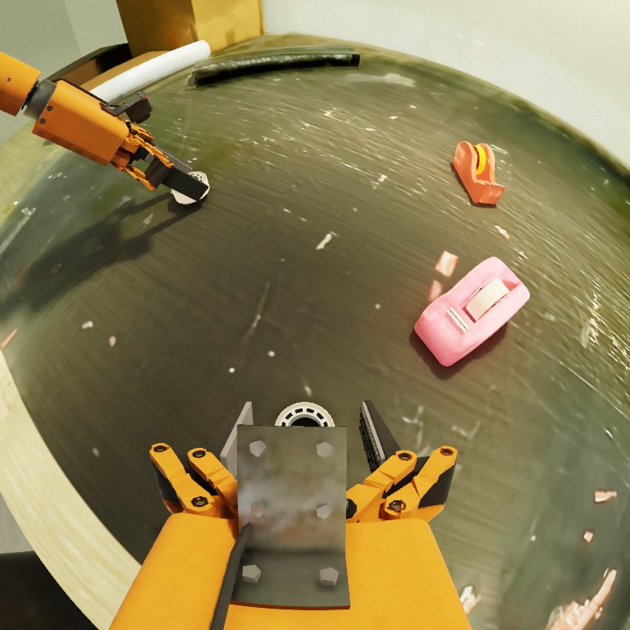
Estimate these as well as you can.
Along the approach direction, how far is the orange tape dispenser at pixel [474, 187] past the fingertips? No need to be exact. -> 17 cm.
Which way should you move, and how far in each direction, so you point directly at the orange tape dispenser at pixel [474, 187]? No need to be exact. -> 20 cm right; 20 cm up.
How far left or right of the fingertips is the pink tape dispenser at pixel [443, 326]? No need to be exact. -> 10 cm right.
Give the two-axis move, ignoring depth, that centers the gripper on point [450, 426]. No need to be exact. -> 11 cm right; 3 cm down.
side-to-side offset of point [207, 255] from fingertips
No need to be exact. -> 10 cm left.
How far forward of the tool tip is the pink tape dispenser at pixel [443, 326], along the tool axis? No need to be exact. -> 4 cm.
Exercise: find the lateral displacement from the fingertips to point [353, 386]. No need to be exact. -> 4 cm right.
Is the white tape roll at pixel [288, 414] less than 1 cm away from the gripper tips or not? -> No.
